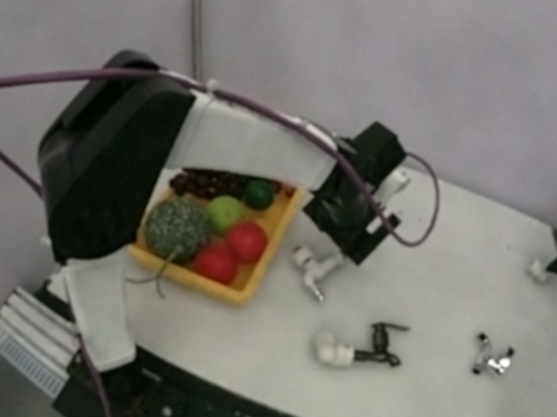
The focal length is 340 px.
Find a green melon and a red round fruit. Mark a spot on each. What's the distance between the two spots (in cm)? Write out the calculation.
Green melon: at (169, 224), depth ≈ 52.2 cm
Red round fruit: at (255, 242), depth ≈ 56.0 cm
Offset across the image ≈ 13.9 cm
Depth offset = 56.0 - 52.2 = 3.8 cm
Total distance = sqrt(offset across the image^2 + depth offset^2) = sqrt(13.9^2 + 3.8^2) = 14.4 cm
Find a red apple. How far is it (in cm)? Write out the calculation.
Position in the image: (211, 269)
Edge pixels: (197, 254), (238, 271)
Size in the image = sqrt((238 - 197)^2 + (271 - 254)^2) = 44 px
True size ≈ 7.3 cm
Depth = focal length * true size / size in the image = 340 * 7.3 / 44 = 56.4 cm
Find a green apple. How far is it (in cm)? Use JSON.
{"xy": [231, 210], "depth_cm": 59.9}
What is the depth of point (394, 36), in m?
0.66
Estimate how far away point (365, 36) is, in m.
0.69
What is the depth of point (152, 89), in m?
0.16
